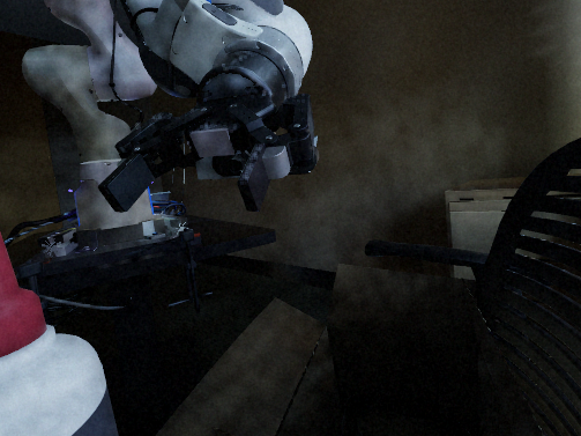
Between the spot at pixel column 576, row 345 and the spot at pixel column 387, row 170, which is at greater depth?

The spot at pixel column 387, row 170.

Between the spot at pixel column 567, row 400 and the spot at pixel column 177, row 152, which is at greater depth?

The spot at pixel column 567, row 400.

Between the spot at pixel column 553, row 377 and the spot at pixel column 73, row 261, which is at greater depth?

The spot at pixel column 73, row 261.

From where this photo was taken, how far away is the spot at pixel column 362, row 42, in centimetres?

176.5 cm.

